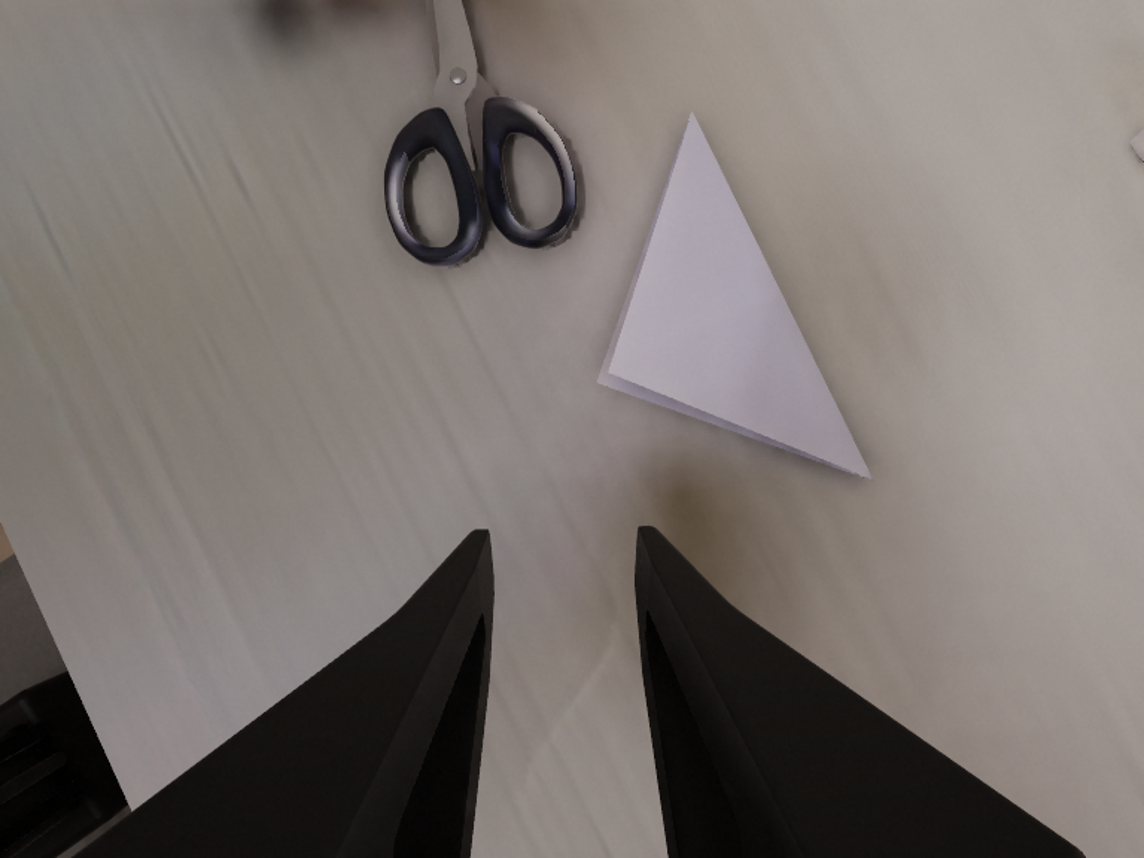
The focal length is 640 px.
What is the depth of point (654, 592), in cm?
9.4
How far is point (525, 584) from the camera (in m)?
0.215
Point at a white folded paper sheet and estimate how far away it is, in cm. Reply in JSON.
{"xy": [705, 306], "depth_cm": 21.1}
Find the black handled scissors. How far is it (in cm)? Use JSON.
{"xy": [456, 73], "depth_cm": 21.4}
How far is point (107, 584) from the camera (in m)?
0.209
